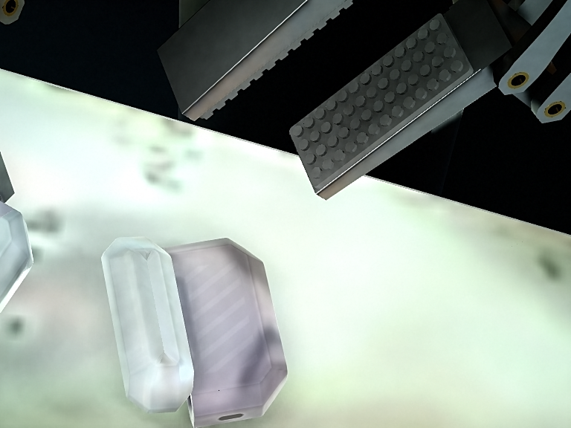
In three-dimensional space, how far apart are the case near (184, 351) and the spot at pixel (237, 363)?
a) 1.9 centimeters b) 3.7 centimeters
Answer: a)
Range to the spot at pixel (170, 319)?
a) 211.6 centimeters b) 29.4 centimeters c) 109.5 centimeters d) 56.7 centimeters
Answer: d)
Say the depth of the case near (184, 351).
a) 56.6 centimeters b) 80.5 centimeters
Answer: a)
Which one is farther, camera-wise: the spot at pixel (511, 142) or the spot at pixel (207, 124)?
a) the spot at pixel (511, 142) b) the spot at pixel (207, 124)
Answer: a)
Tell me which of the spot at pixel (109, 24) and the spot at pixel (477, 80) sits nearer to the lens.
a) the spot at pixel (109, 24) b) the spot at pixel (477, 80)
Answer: b)
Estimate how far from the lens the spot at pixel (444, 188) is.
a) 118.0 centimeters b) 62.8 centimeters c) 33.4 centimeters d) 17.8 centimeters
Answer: a)
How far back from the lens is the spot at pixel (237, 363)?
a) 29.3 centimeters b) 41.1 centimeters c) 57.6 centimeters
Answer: c)
